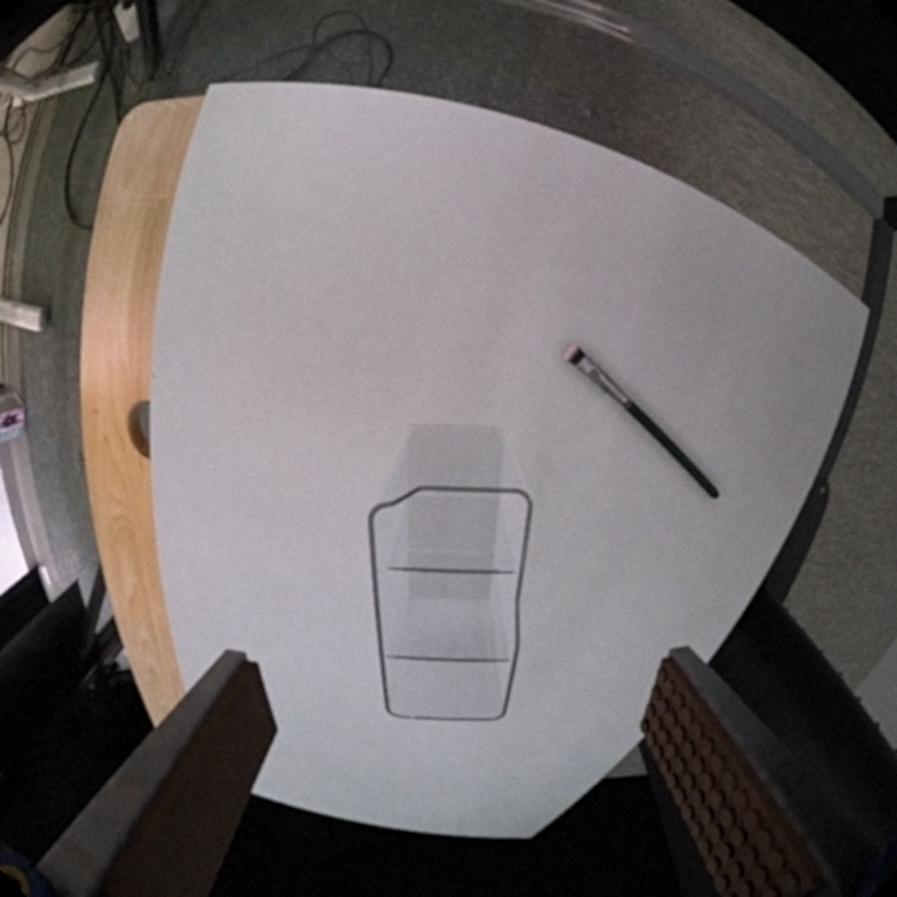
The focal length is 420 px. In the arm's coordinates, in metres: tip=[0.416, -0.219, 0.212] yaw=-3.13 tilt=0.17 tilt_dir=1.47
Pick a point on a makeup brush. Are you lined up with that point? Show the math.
Makeup brush: at (612, 388)
Going straight down, the gripper lands at: (458, 432)
Error right in the image ≈ 0.086 m
Error up in the image ≈ 0.029 m
Image right, in the arm's axes = (cos(yaw), sin(yaw)) = (cos(-3.13), sin(-3.13)) = (-1.000, -0.012)
Image up, in the arm's axes = (-sin(yaw), cos(yaw)) = (0.012, -1.000)
Move = error right × image right + error up × image up = 0.086 × (-1.000, -0.012) + 0.029 × (0.012, -1.000) = (-0.086, -0.030) m
New position = tip + move = (0.416, -0.219) + (-0.086, -0.030) = (0.330, -0.249) m
Distance to move = √((-0.086)² + (-0.030)²) = 0.091 m
Lined up (within 0.02 m)? 0.091 ≥ 0.02, so no
